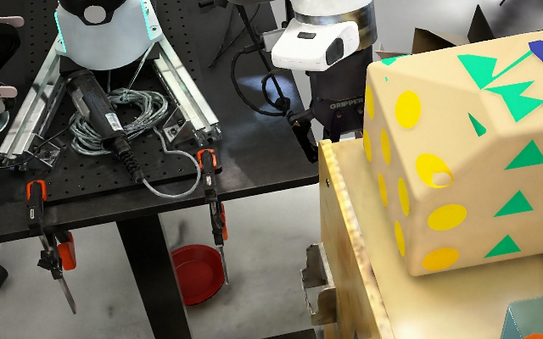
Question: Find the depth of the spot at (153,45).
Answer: approx. 1.41 m

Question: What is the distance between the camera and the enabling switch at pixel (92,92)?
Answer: approx. 1.32 m

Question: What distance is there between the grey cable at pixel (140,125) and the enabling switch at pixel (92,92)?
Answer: approx. 0.10 m

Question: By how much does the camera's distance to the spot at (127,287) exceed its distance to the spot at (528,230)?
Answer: approx. 1.26 m

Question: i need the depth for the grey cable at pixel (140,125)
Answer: approx. 1.31 m

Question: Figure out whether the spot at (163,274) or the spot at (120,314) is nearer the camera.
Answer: the spot at (163,274)

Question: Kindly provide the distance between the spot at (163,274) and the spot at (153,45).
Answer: approx. 0.41 m

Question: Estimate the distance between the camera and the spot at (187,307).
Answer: approx. 1.95 m

